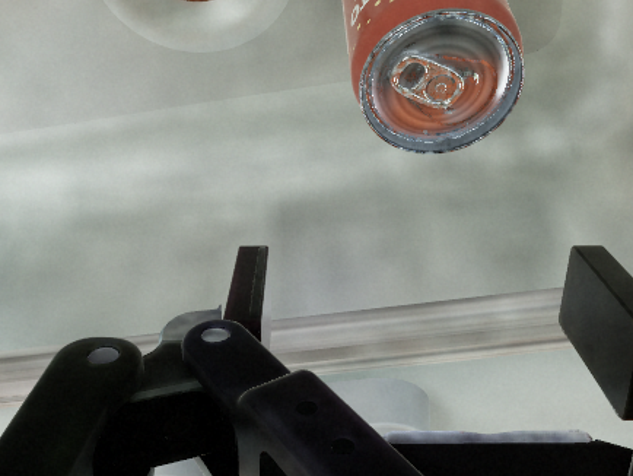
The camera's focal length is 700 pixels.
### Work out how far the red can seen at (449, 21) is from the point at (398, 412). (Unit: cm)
17.3

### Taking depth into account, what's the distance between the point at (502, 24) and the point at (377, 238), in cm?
13.1

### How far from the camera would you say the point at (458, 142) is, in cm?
24.9

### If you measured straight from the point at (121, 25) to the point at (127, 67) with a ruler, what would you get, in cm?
2.1

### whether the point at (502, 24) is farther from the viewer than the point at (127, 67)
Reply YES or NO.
NO

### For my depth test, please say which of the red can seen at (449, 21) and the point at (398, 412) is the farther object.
point at (398, 412)

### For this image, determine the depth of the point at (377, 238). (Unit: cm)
33.0

